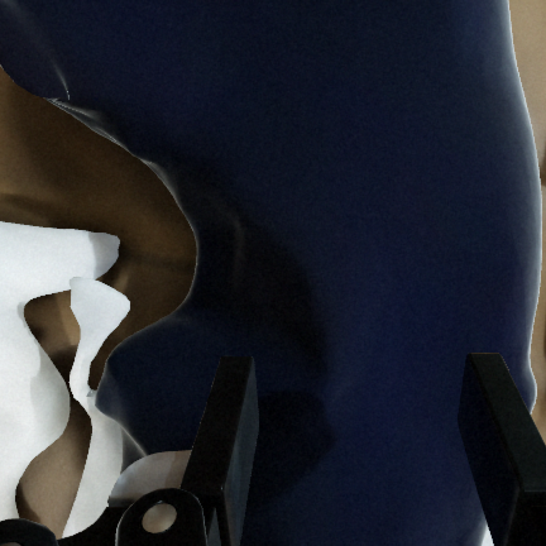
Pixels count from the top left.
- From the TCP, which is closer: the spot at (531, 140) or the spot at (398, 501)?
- The spot at (398, 501)
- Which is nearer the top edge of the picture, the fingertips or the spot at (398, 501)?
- The fingertips
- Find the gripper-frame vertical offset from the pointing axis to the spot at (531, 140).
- 3.3 cm up
